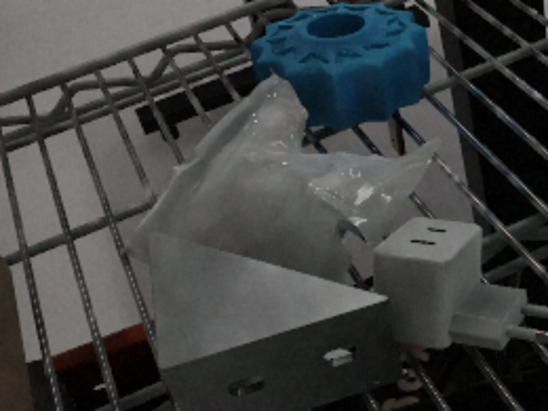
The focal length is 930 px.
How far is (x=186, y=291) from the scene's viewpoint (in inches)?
12.61

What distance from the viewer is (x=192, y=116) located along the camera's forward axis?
6.086ft

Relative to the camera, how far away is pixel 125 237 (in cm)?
166.6

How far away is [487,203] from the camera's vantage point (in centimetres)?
87.2

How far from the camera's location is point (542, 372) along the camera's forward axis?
1.312 ft

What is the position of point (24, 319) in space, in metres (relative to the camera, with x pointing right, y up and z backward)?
(-0.396, -0.186, -1.559)

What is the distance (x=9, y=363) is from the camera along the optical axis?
344 millimetres

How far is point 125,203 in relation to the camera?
1750mm

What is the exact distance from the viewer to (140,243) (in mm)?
403

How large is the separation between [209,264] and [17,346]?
9.2cm

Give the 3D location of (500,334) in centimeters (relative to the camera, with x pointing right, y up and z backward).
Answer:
(7.3, -4.1, -29.2)
